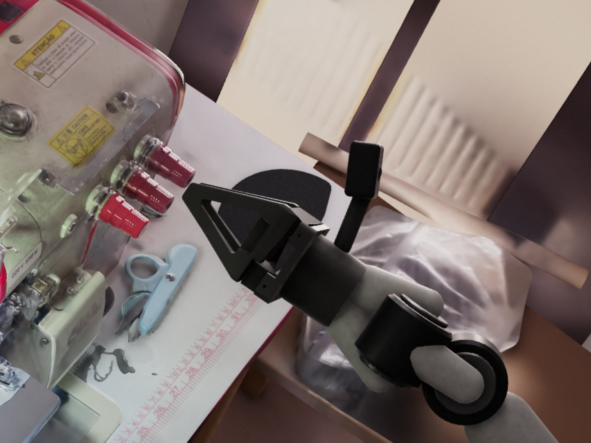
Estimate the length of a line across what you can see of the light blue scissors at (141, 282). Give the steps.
Real size ≈ 4.8 cm
Opposite edges: (125, 273), (171, 300)
Size in pixels = √((171 - 125)² + (300 - 273)²) = 53 px
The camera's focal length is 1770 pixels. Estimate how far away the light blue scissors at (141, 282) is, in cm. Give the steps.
Depth = focal length · real size / size in pixels = 1770 · 4.8 / 53 = 160.3 cm
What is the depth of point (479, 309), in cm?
199.2
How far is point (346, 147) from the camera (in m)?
2.27
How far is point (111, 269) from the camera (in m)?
1.54
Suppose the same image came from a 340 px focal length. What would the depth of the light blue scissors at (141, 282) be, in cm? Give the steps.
Depth = focal length · real size / size in pixels = 340 · 4.8 / 53 = 30.8 cm
